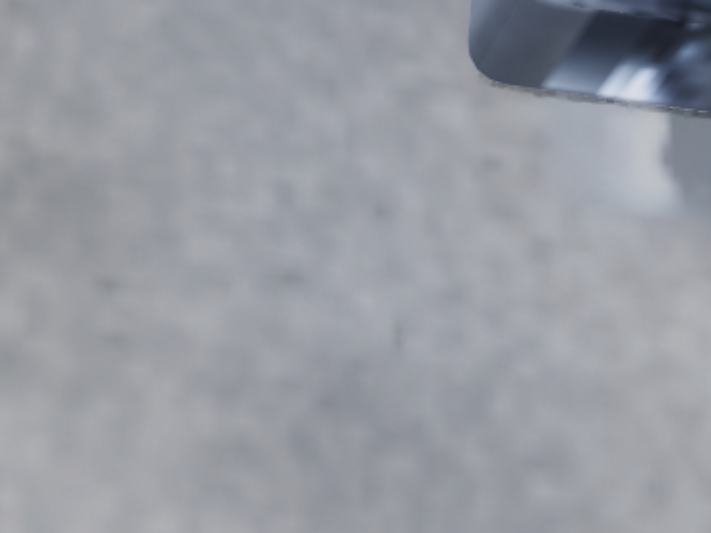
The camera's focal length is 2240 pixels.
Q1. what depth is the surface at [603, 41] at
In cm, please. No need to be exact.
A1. 64 centimetres

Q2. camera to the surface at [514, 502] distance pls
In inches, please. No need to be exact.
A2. 24 inches

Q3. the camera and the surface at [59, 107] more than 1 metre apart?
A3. Nope

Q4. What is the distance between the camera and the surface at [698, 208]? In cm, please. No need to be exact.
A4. 67 centimetres

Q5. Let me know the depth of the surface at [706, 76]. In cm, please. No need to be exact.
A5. 66 centimetres

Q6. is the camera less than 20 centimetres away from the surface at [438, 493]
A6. Nope

